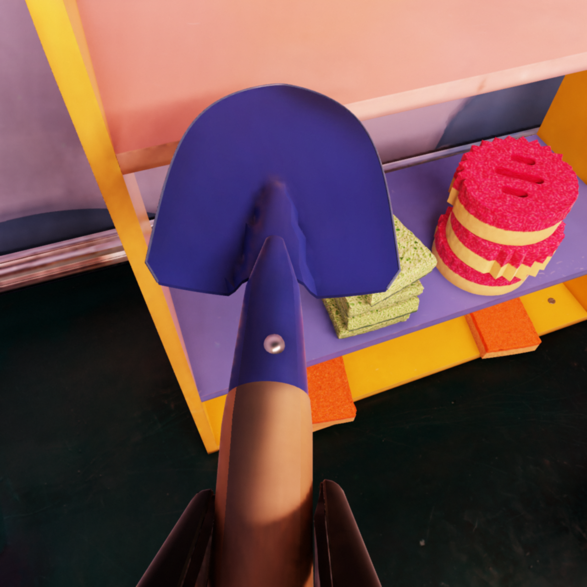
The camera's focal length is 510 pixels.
Relative to my fingertips, how far to the side is the round sponge near (528, 207) in cm? -> 19.8 to the right
